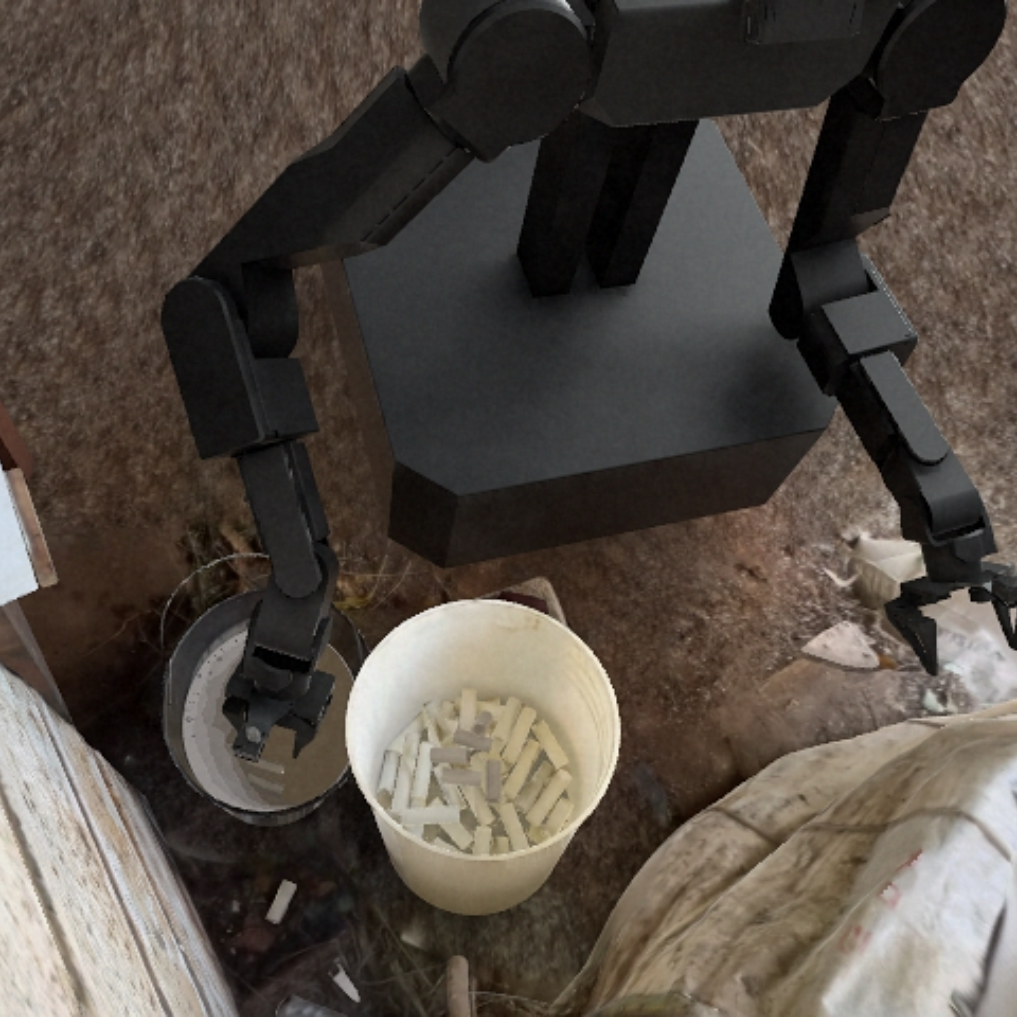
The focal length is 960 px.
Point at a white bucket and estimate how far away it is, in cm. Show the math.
Position in the image: (388, 693)
Edges: (392, 864), (557, 620)
Size in the image = √((557 - 392)² + (864 - 620)²) = 295 px
Real size ≈ 31.3 cm
Distance = focal length · real size / size in the image = 960 · 31.3 / 295 = 101.9 cm
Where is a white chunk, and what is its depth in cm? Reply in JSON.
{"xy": [837, 647], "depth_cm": 132.6}
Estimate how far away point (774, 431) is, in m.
1.198
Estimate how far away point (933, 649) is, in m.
1.044
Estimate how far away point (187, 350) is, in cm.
90.4
